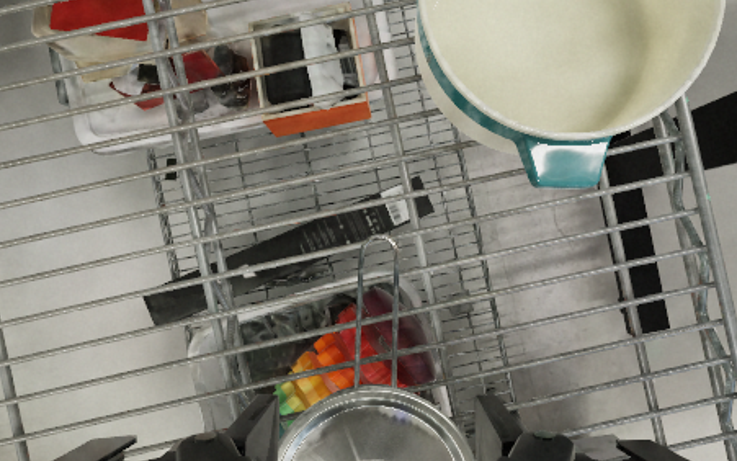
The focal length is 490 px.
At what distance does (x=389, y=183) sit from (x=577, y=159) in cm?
78.9

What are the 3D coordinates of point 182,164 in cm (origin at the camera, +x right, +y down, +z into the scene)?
(-9.7, -3.4, 25.9)

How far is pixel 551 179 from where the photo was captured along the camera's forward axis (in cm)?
20.1

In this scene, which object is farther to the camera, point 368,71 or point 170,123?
point 368,71

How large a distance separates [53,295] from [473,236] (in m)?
0.84

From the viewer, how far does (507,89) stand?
25.5 cm

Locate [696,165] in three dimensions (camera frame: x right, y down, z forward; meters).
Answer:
(0.170, -0.033, 0.250)

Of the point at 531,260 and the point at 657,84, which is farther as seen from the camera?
the point at 531,260

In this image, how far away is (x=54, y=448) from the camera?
3.240ft

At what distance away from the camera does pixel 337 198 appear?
0.99 m

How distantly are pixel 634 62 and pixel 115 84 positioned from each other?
570 millimetres

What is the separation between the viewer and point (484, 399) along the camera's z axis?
14.4cm

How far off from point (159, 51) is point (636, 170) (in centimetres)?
75.3

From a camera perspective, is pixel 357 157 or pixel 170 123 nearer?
pixel 170 123

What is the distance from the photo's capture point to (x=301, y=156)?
991 mm

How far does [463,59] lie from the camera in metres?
0.26

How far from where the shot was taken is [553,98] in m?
0.25
